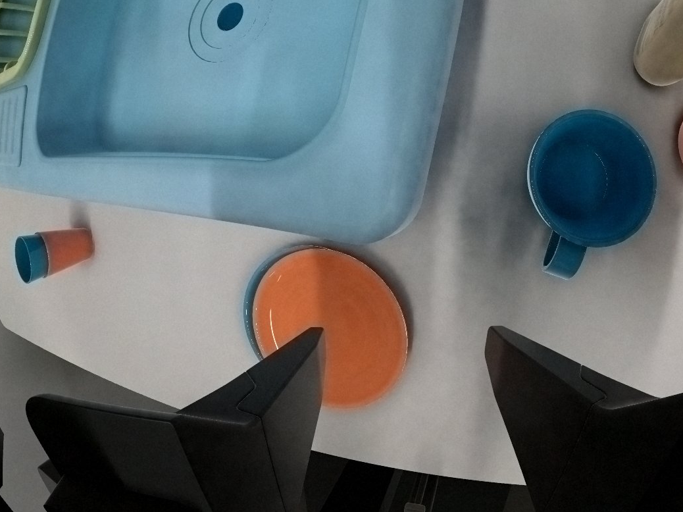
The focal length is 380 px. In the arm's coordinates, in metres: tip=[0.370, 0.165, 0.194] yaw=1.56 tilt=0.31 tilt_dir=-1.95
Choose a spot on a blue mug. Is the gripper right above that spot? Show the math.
Blue mug: pixel (586, 162)
Going straight down, the gripper lands at: (442, 271)
Offset right in the picture ≈ 0.074 m
Offset up in the picture ≈ 0.063 m
Picture right, in the arm's axes = (cos(yaw), sin(yaw)) = (cos(1.56), sin(1.56)) = (0.011, 1.000)
Picture up, in the arm's axes = (-sin(yaw), cos(yaw)) = (-1.000, 0.011)
Move = offset right * picture right + offset up * picture up = 0.074 * (0.011, 1.000) + 0.063 * (-1.000, 0.011) = (-0.062, 0.075) m
New position = tip + move = (0.370, 0.165) + (-0.062, 0.075) = (0.308, 0.240) m
Distance to move = sqrt((-0.062)^2 + 0.075^2) = 0.097 m
Lined up (within 0.02 m)? 0.097 >= 0.02, so no
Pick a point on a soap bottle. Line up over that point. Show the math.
Soap bottle: pixel (670, 51)
Going straight down, the gripper lands at: (442, 271)
Offset right in the picture ≈ 0.106 m
Offset up in the picture ≈ 0.116 m
Picture right, in the arm's axes = (cos(yaw), sin(yaw)) = (cos(1.56), sin(1.56)) = (0.011, 1.000)
Picture up, in the arm's axes = (-sin(yaw), cos(yaw)) = (-1.000, 0.011)
Move = offset right * picture right + offset up * picture up = 0.106 * (0.011, 1.000) + 0.116 * (-1.000, 0.011) = (-0.115, 0.107) m
New position = tip + move = (0.370, 0.165) + (-0.115, 0.107) = (0.255, 0.272) m
Distance to move = sqrt((-0.115)^2 + 0.107^2) = 0.157 m
Already lined up (within 0.02 m)? 0.157 >= 0.02, so no
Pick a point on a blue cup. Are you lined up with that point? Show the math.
Blue cup: pixel (35, 268)
Going straight down, the gripper lands at: (442, 271)
Offset right in the picture ≈ -0.305 m
Offset up in the picture ≈ 0.003 m
Picture right, in the arm's axes = (cos(yaw), sin(yaw)) = (cos(1.56), sin(1.56)) = (0.011, 1.000)
Picture up, in the arm's axes = (-sin(yaw), cos(yaw)) = (-1.000, 0.011)
Move = offset right * picture right + offset up * picture up = -0.305 * (0.011, 1.000) + 0.003 * (-1.000, 0.011) = (-0.006, -0.305) m
New position = tip + move = (0.370, 0.165) + (-0.006, -0.305) = (0.364, -0.140) m
Distance to move = sqrt((-0.006)^2 + (-0.305)^2) = 0.305 m
Lined up (within 0.02 m)? 0.305 >= 0.02, so no
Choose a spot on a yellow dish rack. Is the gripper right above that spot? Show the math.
Yellow dish rack: pixel (29, 52)
Going straight down, the gripper lands at: (442, 271)
Offset right in the picture ≈ -0.226 m
Offset up in the picture ≈ 0.148 m
Picture right, in the arm's axes = (cos(yaw), sin(yaw)) = (cos(1.56), sin(1.56)) = (0.011, 1.000)
Picture up, in the arm's axes = (-sin(yaw), cos(yaw)) = (-1.000, 0.011)
Move = offset right * picture right + offset up * picture up = -0.226 * (0.011, 1.000) + 0.148 * (-1.000, 0.011) = (-0.150, -0.224) m
New position = tip + move = (0.370, 0.165) + (-0.150, -0.224) = (0.220, -0.059) m
Distance to move = sqrt((-0.150)^2 + (-0.224)^2) = 0.270 m
Lined up (within 0.02 m)? 0.270 >= 0.02, so no
